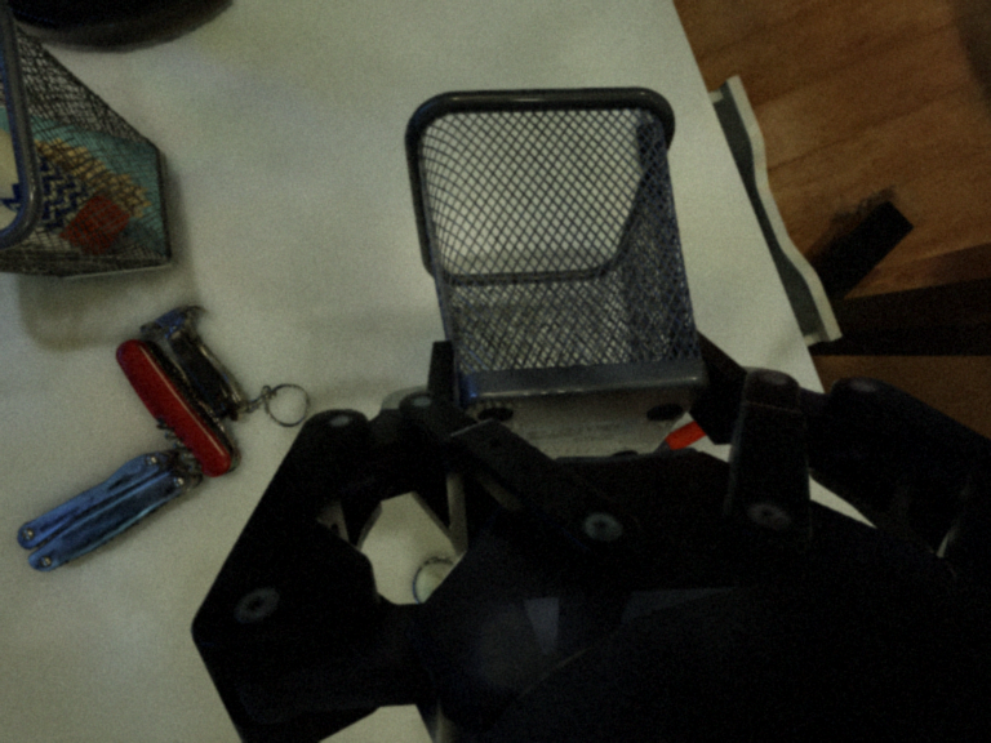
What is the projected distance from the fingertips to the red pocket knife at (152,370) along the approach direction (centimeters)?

10.2 cm

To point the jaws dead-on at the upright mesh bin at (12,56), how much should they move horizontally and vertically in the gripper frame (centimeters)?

19.1 cm left / 9.4 cm up

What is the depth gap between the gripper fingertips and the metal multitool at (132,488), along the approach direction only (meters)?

0.078 m

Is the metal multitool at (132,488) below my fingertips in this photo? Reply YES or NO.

YES

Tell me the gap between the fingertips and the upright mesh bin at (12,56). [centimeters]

22.3 cm

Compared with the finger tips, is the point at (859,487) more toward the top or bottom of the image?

bottom

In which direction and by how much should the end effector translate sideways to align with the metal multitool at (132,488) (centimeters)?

22.1 cm left

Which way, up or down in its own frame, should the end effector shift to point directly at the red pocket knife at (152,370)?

down

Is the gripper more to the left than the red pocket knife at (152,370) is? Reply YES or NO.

NO

